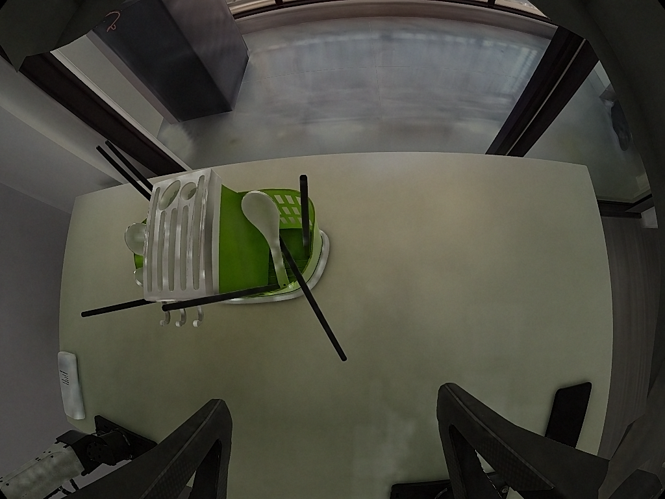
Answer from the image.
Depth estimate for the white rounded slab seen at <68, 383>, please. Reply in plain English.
0.390 metres.
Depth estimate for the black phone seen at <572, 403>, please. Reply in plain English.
0.292 metres.
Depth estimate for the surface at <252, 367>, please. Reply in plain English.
0.386 metres.
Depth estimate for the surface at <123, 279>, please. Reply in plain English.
0.451 metres.
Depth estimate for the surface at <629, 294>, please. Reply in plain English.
0.894 metres.
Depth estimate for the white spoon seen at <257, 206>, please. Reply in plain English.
0.317 metres.
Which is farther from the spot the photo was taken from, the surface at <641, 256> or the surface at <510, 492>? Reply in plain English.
I think the surface at <641, 256>.
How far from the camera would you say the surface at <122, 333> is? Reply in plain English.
Roughly 0.427 metres from the viewpoint.
